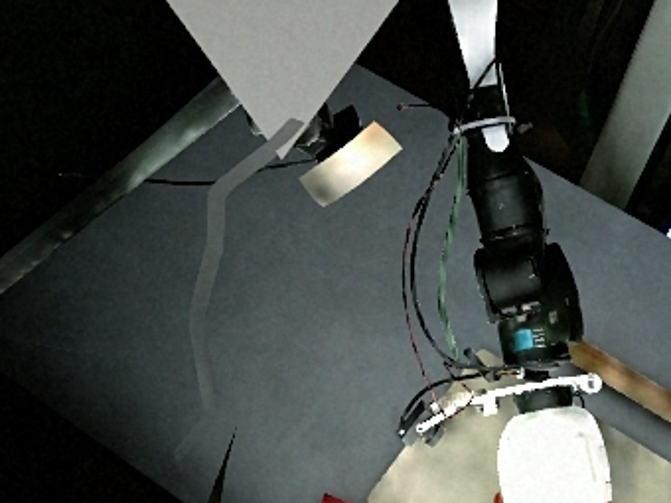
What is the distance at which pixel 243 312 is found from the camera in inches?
50.18

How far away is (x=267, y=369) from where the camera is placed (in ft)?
4.052

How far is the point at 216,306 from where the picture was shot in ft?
4.183

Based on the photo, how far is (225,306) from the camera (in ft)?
4.188

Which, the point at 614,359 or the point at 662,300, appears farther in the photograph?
the point at 662,300

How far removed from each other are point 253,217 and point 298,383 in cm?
21.9

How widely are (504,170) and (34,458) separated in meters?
0.717

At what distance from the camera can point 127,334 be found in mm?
1241

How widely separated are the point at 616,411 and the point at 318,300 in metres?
0.327

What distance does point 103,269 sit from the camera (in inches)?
50.68

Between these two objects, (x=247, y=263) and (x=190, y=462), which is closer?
(x=190, y=462)

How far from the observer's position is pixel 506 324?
1.065 metres

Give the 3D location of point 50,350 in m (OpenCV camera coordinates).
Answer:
(-0.291, 0.100, 1.218)

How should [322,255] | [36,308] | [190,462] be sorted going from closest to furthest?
1. [190,462]
2. [36,308]
3. [322,255]

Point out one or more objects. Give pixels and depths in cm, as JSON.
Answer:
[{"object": "wooden rolling pin", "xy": [638, 387], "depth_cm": 124.7}]

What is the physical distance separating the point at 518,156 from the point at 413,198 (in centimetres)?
32.3

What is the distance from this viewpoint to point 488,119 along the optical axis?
1078 millimetres

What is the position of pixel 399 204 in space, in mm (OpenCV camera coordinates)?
(72, -53, 1391)
